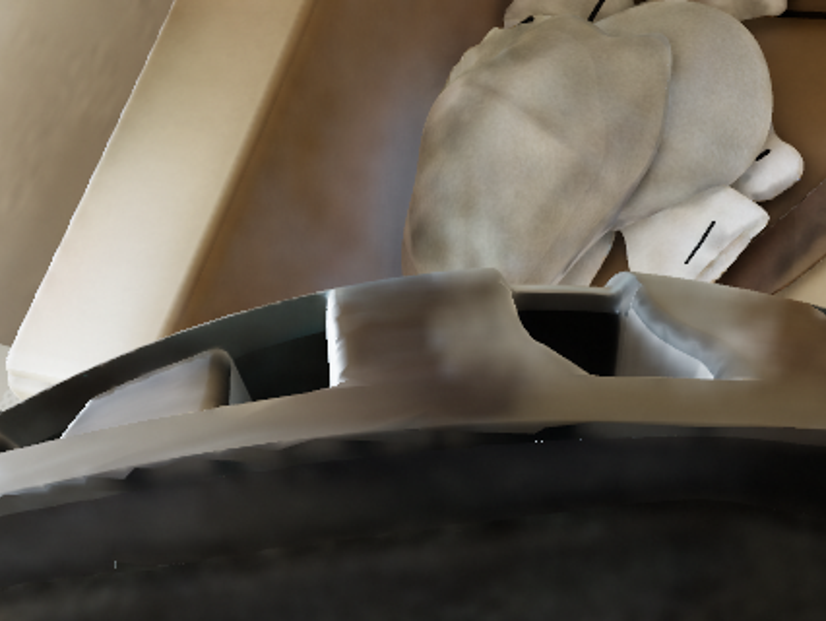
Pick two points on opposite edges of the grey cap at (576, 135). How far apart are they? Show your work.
Physical span ≈ 27.3 cm
Endpoints: (403, 235), (752, 35)
Span in the image = sqrt((752 - 403)^2 + (235 - 35)^2) = 402 px
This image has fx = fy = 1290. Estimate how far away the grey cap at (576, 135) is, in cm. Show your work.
Depth = focal length * physical span / span in the image = 1290 * 27.3 / 402 = 87.6 cm
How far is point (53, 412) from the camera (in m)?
0.163
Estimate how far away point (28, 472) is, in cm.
9.3
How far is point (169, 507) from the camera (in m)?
0.084
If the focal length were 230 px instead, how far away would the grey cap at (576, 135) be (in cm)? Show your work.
Depth = focal length * physical span / span in the image = 230 * 27.3 / 402 = 15.6 cm
